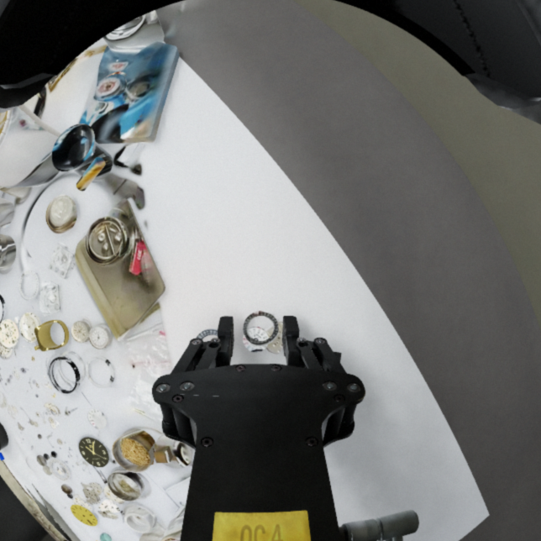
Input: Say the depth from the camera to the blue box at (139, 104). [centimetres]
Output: ~20 centimetres
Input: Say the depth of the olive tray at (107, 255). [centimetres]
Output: ~19 centimetres
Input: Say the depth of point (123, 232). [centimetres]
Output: ~19 centimetres
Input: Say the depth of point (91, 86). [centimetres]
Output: ~20 centimetres
